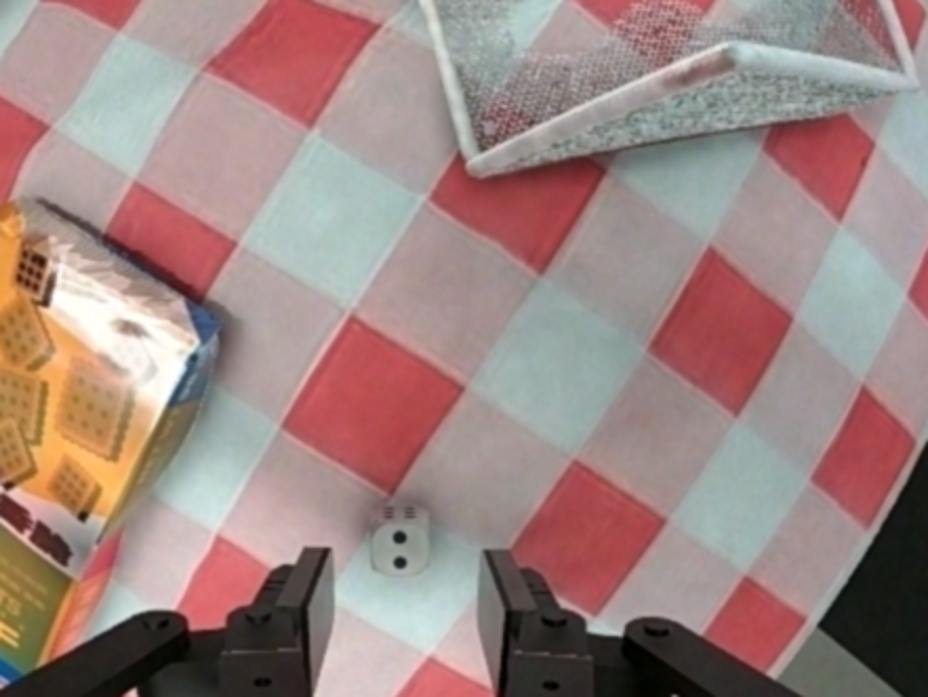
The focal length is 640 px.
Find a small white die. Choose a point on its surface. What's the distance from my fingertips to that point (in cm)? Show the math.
Where the fingertips would meet: pixel (406, 594), depth ≈ 14.9 cm
Small white die: pixel (398, 533), depth ≈ 17.7 cm
Ahead = object depth - fingertip depth = 17.7 - 14.9 = 2.8 cm
Right of the fingertips ≈ -0.1 cm
Down from the fingertips ≈ -0.9 cm
Total distance = √(ahead² + right² + down²) = √(2.8² + (-0.1)² + (-0.9)²) = 2.9 cm
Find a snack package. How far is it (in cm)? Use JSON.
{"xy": [83, 356], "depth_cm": 16.7}
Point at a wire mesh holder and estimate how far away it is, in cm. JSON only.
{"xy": [853, 81], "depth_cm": 11.1}
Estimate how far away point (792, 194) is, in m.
0.176
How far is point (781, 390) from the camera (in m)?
0.184
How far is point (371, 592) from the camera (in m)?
0.198
